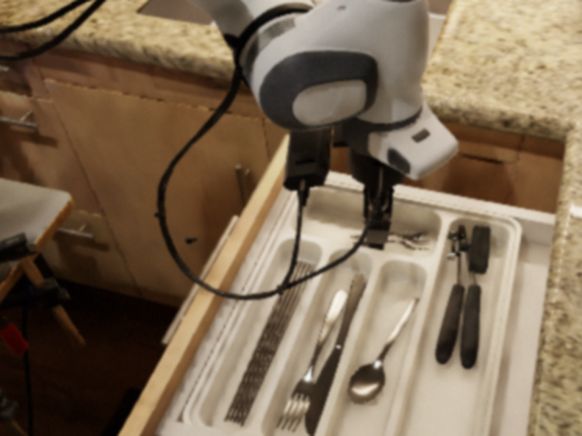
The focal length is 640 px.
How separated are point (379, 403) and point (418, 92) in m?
0.334

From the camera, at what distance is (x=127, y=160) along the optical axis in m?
1.250

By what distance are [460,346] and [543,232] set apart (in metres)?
0.206

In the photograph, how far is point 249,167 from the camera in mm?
1144

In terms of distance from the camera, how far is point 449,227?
815 mm

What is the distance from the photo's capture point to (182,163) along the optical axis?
120.0cm

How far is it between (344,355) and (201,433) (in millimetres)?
169

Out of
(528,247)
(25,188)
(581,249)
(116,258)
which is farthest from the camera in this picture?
(116,258)

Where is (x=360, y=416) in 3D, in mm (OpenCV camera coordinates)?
(75, 214, 679)

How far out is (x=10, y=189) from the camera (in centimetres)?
100.0

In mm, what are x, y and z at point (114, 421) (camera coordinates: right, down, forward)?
(-374, 439, 1419)

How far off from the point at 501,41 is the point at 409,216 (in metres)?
0.327

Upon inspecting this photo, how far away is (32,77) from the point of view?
1179 mm

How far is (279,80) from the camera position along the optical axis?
57.3cm

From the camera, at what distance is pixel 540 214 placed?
2.629ft

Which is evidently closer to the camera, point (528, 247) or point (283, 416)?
point (283, 416)

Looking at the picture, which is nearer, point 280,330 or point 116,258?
point 280,330
